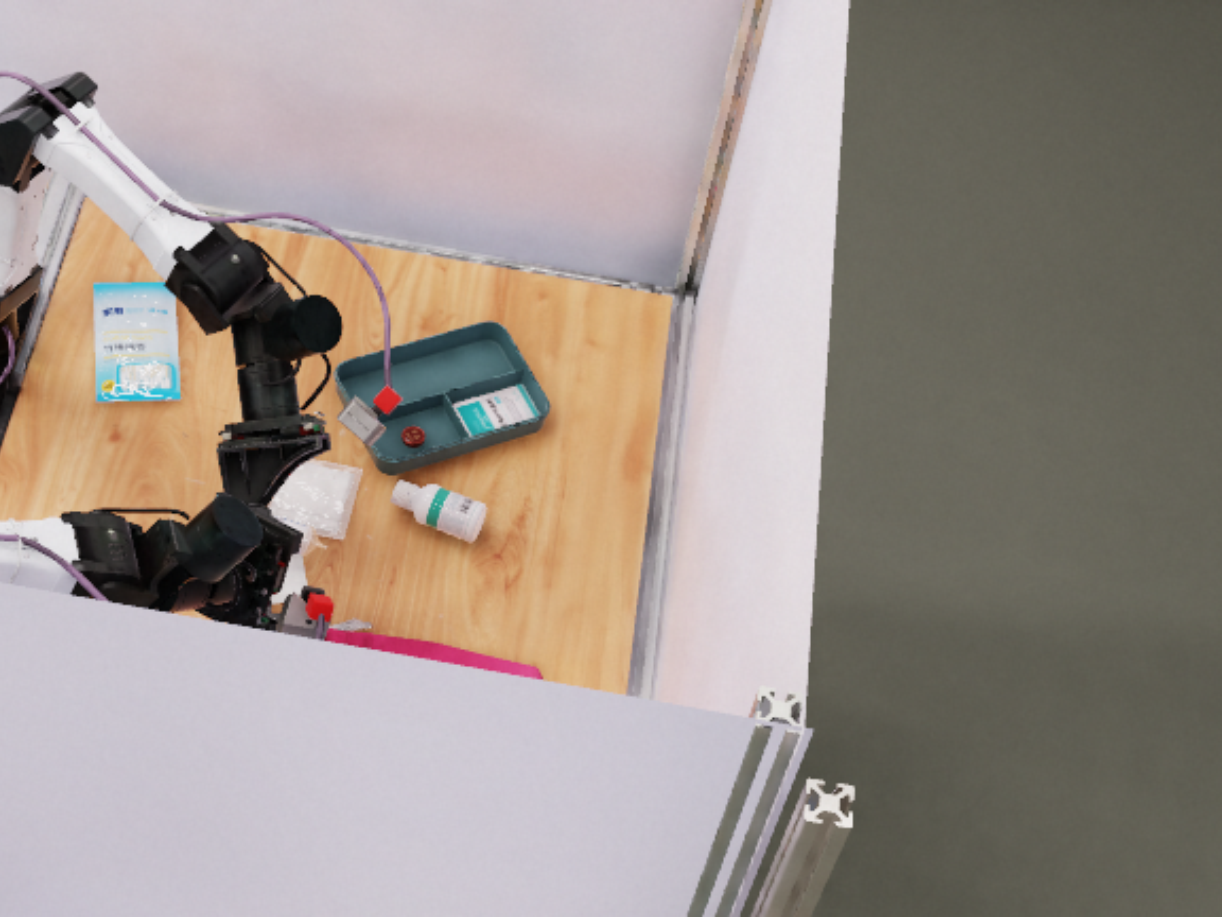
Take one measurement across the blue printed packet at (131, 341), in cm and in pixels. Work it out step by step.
Physical span: about 9.1 cm
Edge pixels: (95, 342), (177, 340)
Apparent span = sqrt((177 - 95)^2 + (342 - 340)^2) = 82 px
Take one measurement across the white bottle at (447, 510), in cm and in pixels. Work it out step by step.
Physical span: about 8.3 cm
Edge pixels: (409, 496), (481, 524)
Apparent span = sqrt((481 - 409)^2 + (524 - 496)^2) = 77 px
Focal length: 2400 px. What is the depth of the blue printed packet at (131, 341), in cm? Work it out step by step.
Depth = focal length * physical span / apparent span = 2400 * 9.1 / 82 = 266.3 cm
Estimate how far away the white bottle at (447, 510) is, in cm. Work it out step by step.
Depth = focal length * physical span / apparent span = 2400 * 8.3 / 77 = 258.7 cm
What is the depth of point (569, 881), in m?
1.610
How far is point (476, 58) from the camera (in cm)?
270.5
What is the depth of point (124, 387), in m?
2.671
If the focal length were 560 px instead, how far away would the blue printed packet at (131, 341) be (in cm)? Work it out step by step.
Depth = focal length * physical span / apparent span = 560 * 9.1 / 82 = 62.1 cm
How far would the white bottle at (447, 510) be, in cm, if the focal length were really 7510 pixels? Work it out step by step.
Depth = focal length * physical span / apparent span = 7510 * 8.3 / 77 = 809.5 cm
